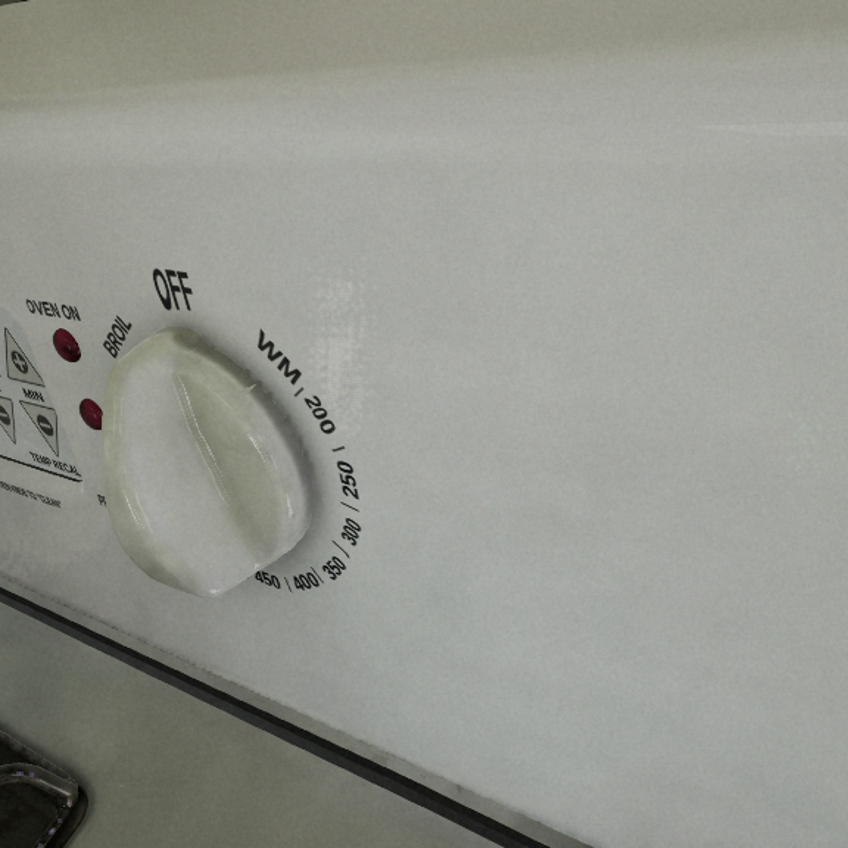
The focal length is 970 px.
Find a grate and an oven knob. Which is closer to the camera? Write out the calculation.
Grate: pixel (56, 786), depth ≈ 40.3 cm
Oven knob: pixel (167, 414), depth ≈ 18.0 cm
Compare the depths: 18.0 < 40.3
Closer: oven knob
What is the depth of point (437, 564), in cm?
17.6
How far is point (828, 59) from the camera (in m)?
0.102
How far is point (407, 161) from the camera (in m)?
0.136
